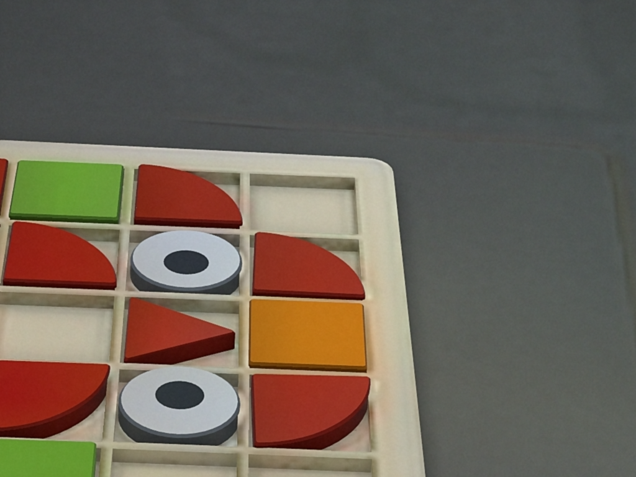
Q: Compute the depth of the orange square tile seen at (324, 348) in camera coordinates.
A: I'd estimate 56.3cm.
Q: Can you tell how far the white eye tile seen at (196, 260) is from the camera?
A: Close to 59.0cm.
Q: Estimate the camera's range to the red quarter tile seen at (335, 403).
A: Maybe 54.5cm.
